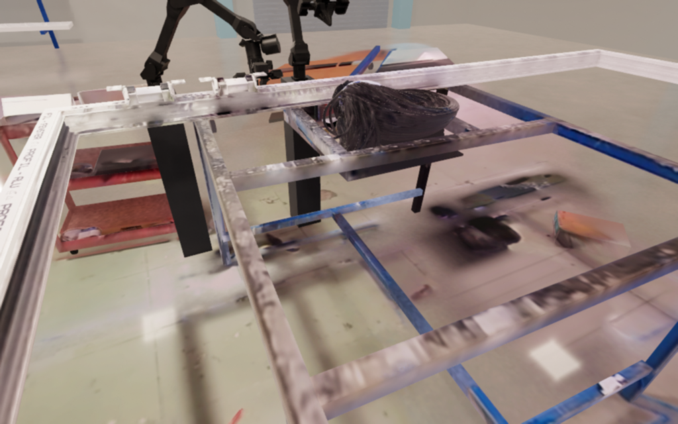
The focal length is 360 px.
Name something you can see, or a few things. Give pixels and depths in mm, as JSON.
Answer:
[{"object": "dark case", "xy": [124, 160], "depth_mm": 1788}, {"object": "orange carton", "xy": [573, 232], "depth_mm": 1946}]

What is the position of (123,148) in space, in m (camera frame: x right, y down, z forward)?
(-1.121, -0.329, 1.897)

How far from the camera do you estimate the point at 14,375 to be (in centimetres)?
45.7

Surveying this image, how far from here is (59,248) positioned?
5.881 feet

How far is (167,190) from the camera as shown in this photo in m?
1.65

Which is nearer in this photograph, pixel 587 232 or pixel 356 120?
pixel 356 120

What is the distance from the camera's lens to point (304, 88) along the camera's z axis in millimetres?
1361

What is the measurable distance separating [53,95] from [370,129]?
154.5 centimetres

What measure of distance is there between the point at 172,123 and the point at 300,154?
0.74 meters

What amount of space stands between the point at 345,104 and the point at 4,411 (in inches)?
41.80

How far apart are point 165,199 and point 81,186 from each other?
21.32 inches

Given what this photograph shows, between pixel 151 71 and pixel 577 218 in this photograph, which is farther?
pixel 577 218

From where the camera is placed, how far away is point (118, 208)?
2.10 meters

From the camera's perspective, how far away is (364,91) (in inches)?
46.21

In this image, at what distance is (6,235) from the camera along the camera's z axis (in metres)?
0.58

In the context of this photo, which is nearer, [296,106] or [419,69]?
[296,106]

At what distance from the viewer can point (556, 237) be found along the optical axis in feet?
6.54

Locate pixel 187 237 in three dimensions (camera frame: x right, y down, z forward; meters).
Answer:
(-0.755, 0.127, 1.812)
